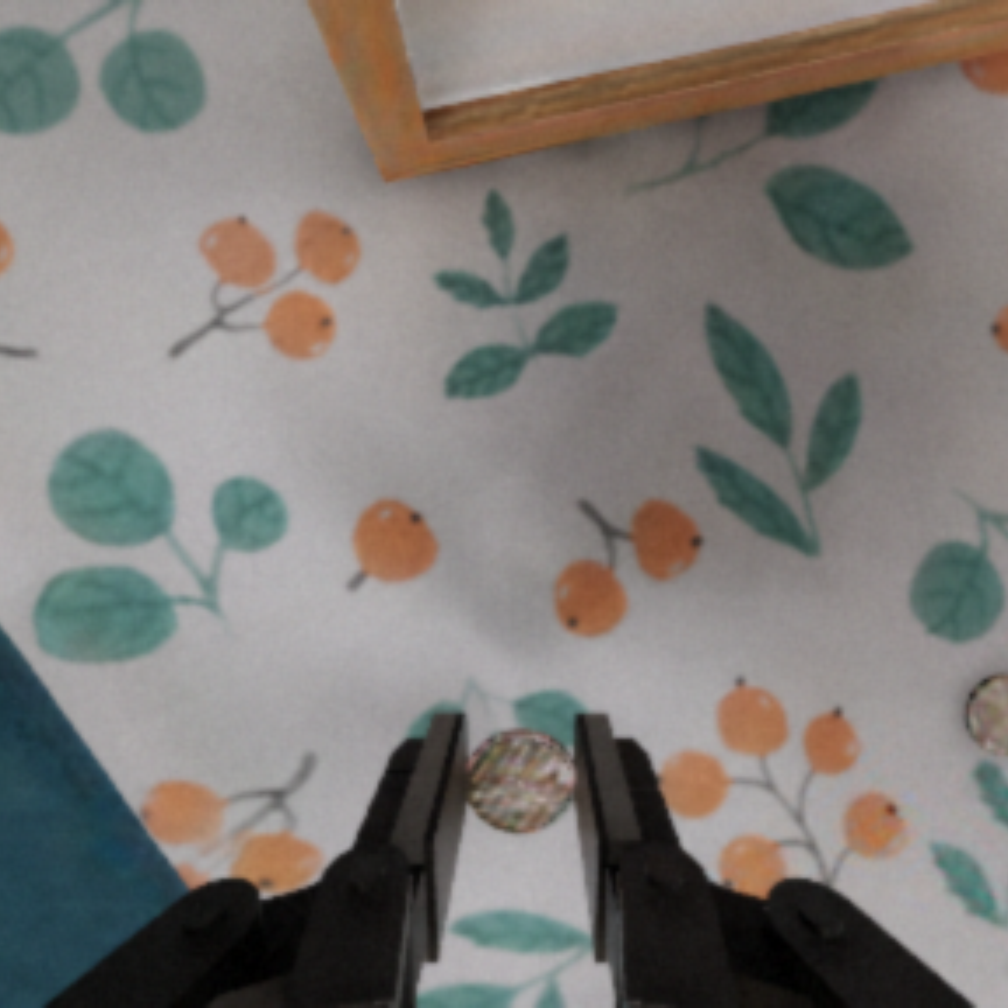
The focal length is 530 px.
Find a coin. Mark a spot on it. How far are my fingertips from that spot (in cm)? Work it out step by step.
Where the fingertips would meet: at (520, 771), depth ~ 11.1 cm
Coin: at (537, 799), depth ~ 11.8 cm
Forward = object depth - fingertip depth = 11.8 - 11.1 = 0.7 cm
Right of the fingertips ~ 0.4 cm
Down from the fingertips ~ 1.0 cm
Straight-line distance = sqrt(forward**2 + right**2 + down**2) = sqrt(0.7**2 + 0.4**2 + 1.0**2) = 1.3 cm
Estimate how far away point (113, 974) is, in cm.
6.0
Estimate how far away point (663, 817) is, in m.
0.089
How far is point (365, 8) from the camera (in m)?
0.106
